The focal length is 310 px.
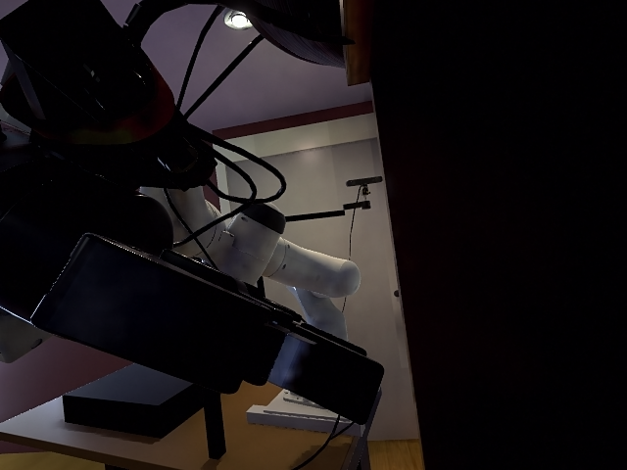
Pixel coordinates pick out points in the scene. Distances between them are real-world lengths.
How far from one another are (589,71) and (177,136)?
0.29m

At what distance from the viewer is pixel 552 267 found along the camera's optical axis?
22.7 cm

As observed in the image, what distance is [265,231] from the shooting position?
593mm

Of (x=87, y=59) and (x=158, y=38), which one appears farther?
(x=158, y=38)

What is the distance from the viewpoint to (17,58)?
119 mm

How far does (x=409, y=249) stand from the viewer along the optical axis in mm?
241

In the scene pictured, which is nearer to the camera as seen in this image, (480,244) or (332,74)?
(480,244)

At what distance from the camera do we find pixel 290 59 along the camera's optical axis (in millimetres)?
1627

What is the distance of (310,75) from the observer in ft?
5.75

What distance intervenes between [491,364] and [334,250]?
1800 millimetres

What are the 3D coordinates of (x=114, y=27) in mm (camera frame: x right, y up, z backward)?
(-84, 87, -129)

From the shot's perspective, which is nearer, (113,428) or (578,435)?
(578,435)

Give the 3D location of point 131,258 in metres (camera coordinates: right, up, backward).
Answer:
(-0.051, -0.006, -0.086)

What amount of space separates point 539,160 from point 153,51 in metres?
1.80

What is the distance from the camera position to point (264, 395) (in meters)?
1.01

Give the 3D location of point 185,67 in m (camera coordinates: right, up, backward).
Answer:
(-0.671, 0.881, -1.612)

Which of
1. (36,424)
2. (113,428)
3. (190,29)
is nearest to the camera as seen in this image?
(113,428)

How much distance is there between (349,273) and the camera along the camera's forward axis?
80.3 cm

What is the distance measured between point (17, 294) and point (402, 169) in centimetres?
23.4

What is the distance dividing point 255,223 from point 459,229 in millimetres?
417

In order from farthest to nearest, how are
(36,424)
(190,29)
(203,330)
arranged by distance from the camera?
(190,29), (36,424), (203,330)

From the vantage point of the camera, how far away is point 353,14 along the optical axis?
0.18 metres

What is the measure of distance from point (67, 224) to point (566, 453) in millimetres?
342
